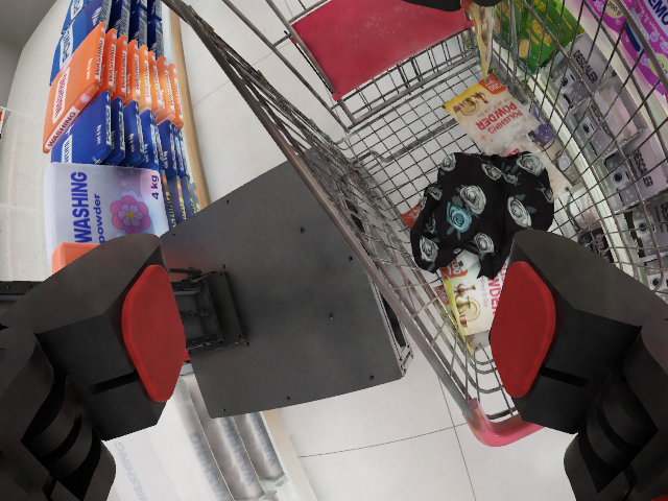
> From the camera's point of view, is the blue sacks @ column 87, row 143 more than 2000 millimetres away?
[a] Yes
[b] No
[b]
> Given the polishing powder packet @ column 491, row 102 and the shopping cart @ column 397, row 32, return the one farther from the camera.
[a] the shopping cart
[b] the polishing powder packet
[b]
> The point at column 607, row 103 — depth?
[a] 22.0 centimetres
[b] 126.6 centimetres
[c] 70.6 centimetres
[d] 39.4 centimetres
[d]
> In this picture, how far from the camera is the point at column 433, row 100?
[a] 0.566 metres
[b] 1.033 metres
[b]
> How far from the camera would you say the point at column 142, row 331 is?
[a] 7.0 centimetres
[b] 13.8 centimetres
[a]
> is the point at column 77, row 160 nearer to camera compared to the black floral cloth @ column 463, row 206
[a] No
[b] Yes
[a]
